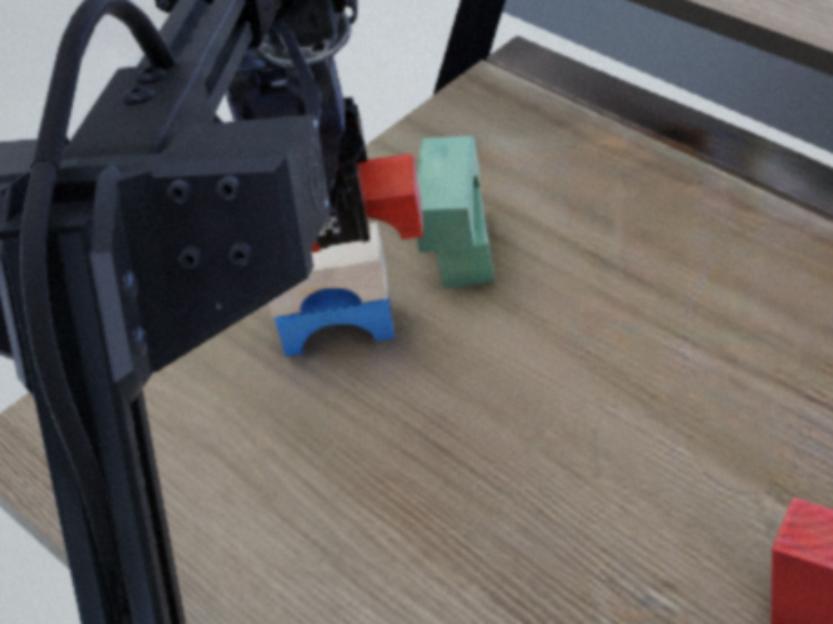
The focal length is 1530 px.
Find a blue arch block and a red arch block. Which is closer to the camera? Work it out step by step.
Blue arch block: at (354, 309), depth ≈ 79.6 cm
Red arch block: at (383, 193), depth ≈ 71.7 cm
Compare the depths: 71.7 < 79.6
Answer: red arch block
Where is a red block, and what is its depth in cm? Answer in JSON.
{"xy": [815, 532], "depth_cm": 62.4}
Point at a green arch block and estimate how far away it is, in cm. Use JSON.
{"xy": [443, 191], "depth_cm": 80.9}
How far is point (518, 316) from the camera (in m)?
0.82
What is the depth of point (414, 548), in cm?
71.1
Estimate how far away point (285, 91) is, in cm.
66.9
